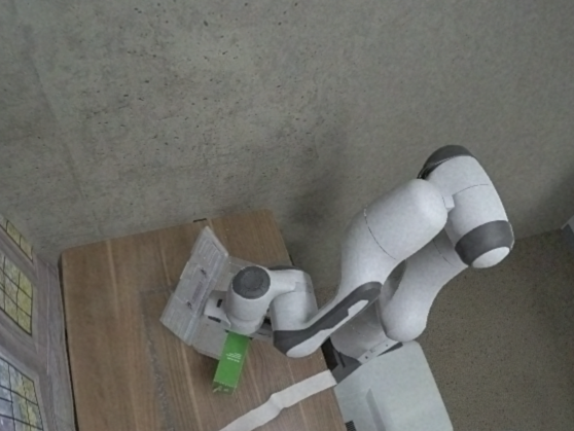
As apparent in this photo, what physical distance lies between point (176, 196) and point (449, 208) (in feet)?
2.80

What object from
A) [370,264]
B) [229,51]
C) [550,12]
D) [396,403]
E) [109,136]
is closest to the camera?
[370,264]

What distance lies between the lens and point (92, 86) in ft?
2.71

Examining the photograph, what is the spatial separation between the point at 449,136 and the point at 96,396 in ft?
4.71

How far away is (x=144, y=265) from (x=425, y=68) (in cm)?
103.6

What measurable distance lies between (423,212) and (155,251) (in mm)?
924

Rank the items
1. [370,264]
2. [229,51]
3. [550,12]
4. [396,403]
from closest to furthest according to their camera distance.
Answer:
[370,264], [229,51], [550,12], [396,403]

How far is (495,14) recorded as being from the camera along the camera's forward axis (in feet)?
3.32

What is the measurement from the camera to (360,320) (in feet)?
3.35

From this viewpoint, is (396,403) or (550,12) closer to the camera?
(550,12)

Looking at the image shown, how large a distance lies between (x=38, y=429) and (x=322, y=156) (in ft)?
3.57

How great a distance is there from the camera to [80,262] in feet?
3.98

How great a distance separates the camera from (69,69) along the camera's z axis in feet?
2.52

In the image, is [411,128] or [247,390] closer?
[247,390]

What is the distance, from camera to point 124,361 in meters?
1.06

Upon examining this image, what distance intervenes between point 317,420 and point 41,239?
1.01 metres

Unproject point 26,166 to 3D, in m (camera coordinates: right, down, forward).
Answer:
(-0.654, -0.146, 0.917)

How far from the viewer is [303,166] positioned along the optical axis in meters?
1.33

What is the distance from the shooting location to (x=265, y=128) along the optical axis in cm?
113.5

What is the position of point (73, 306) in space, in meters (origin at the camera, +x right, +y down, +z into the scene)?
(-0.643, 0.265, 1.126)

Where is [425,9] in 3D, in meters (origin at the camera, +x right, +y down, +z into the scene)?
(0.363, -0.524, 0.948)

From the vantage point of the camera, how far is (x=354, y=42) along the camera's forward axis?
3.219 ft

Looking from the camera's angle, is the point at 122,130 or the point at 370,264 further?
the point at 122,130
